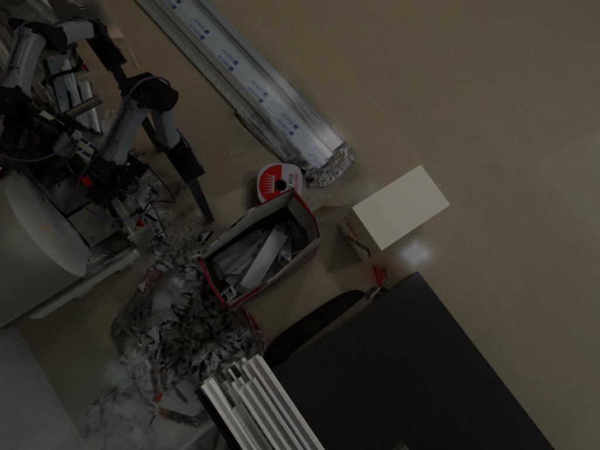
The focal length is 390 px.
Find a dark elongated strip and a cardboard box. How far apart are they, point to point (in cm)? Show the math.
Dark elongated strip: at (302, 329), depth ≈ 210.4 cm
Cardboard box: at (376, 222), depth ≈ 201.8 cm
Offset in the image plane ≈ 68.8 cm
Depth offset = 210.4 − 201.8 = 8.6 cm
Straight-line distance = √(offset in the image plane² + depth offset²) = √(68.8² + 8.6²) = 69.3 cm
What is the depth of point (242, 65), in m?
2.535
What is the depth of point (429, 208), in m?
2.069
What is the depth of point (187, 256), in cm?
221.4
